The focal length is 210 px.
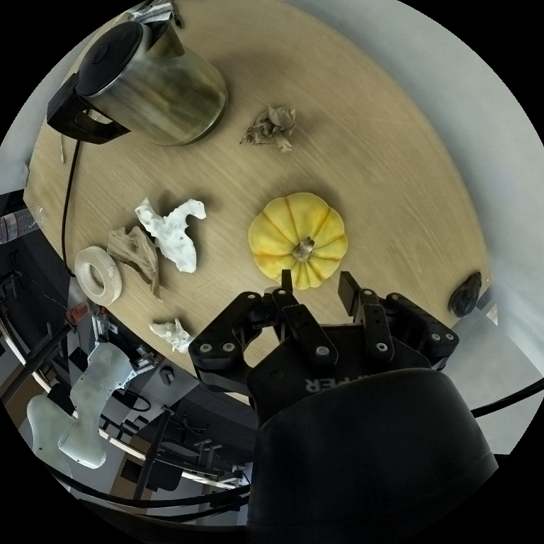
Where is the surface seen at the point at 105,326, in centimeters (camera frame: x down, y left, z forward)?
(17.7, 53.7, 49.6)

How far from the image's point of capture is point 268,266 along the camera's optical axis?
10.18 inches

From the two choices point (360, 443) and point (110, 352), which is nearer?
point (360, 443)

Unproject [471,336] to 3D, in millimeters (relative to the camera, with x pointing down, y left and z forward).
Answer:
(166, -511, 333)

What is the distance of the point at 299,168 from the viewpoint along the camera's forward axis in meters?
0.264

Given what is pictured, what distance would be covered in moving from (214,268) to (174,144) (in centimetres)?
20.4

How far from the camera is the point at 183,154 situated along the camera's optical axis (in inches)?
10.10

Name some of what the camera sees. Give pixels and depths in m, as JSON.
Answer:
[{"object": "brown paper", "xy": [145, 261], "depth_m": 0.316}, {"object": "yellow pumpkin", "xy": [297, 229], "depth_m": 0.235}, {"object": "clear water bottle", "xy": [44, 220], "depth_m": 0.282}, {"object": "large tape roll", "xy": [113, 286], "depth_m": 0.323}, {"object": "white crumpled sheet", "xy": [171, 226], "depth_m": 0.278}]

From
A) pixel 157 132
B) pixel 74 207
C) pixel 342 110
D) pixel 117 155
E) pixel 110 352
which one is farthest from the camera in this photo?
pixel 110 352

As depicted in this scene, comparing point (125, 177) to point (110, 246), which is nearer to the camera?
point (125, 177)

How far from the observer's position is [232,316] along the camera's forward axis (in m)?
0.102

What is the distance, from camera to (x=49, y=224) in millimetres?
296

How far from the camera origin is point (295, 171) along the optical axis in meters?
0.266

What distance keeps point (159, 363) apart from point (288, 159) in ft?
2.240

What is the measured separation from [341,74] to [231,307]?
1.146 ft

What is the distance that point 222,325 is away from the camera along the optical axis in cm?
9.4

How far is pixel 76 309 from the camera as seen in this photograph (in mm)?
450

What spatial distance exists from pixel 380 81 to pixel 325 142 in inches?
6.22
